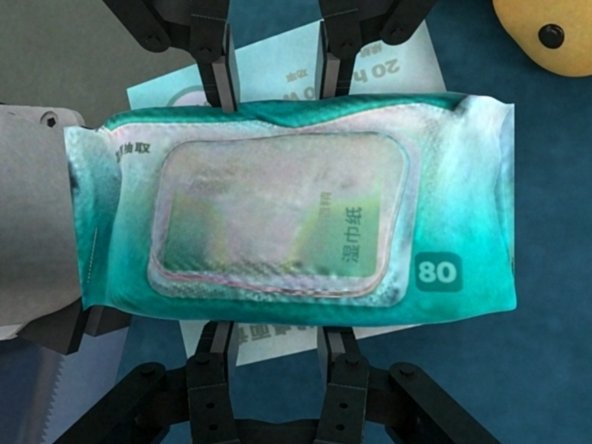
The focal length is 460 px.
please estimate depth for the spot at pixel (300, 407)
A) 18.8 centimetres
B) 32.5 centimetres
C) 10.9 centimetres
B) 32.5 centimetres
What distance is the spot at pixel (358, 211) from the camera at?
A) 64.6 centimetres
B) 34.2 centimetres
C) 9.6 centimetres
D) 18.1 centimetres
D) 18.1 centimetres
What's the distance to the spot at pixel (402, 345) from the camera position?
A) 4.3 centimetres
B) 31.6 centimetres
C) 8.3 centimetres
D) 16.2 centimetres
B) 31.6 centimetres
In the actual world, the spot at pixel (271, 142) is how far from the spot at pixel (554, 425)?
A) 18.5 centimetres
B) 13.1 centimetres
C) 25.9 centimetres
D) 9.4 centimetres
C) 25.9 centimetres
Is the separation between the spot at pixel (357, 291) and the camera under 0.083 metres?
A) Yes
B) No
B) No
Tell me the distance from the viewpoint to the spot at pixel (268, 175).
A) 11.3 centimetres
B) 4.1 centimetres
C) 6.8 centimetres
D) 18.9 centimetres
D) 18.9 centimetres
